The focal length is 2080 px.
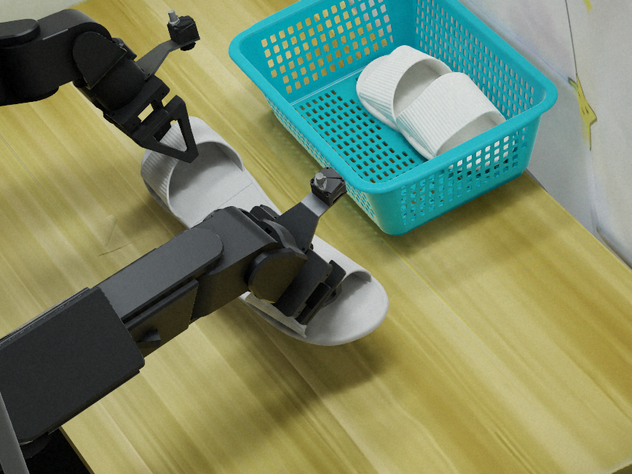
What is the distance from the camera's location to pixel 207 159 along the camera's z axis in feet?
7.614

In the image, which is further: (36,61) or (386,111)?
(386,111)

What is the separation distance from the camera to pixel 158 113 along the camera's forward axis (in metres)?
2.217

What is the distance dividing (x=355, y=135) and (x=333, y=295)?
35.3cm

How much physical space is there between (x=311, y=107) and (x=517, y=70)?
277 mm

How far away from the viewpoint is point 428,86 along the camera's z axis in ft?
7.593

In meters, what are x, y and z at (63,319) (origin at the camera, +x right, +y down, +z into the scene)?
(-0.211, 0.069, 1.738)

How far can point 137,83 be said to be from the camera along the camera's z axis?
222.0 cm

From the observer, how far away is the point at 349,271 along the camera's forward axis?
2.083 metres

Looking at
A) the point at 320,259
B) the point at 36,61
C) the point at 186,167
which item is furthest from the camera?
the point at 186,167

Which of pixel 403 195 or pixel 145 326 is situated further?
pixel 403 195

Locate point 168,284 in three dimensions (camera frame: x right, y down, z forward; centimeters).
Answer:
(-13.0, 4.2, 183.2)

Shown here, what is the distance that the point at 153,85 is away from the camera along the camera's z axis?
2.214 metres

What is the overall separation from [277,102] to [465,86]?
21.1cm

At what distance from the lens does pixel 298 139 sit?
2.385 meters

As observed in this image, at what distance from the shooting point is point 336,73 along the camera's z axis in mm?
2456

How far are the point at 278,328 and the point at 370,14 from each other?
50.3 cm
